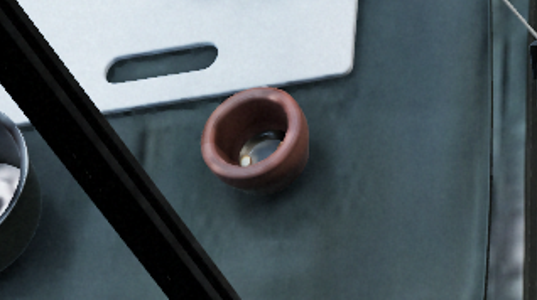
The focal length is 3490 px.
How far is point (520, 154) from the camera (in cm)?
216.1
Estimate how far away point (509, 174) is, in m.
2.155
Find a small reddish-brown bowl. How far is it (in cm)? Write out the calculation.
Pixel: (254, 120)
Edges: (219, 180), (297, 102)
Size in pixels = √((297 - 219)² + (180 - 102)²) = 110 px
Physical size ≈ 6.9 cm
Depth = focal length · physical size / size in pixels = 3490 · 6.9 / 110 = 218.9 cm
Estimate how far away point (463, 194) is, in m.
2.157
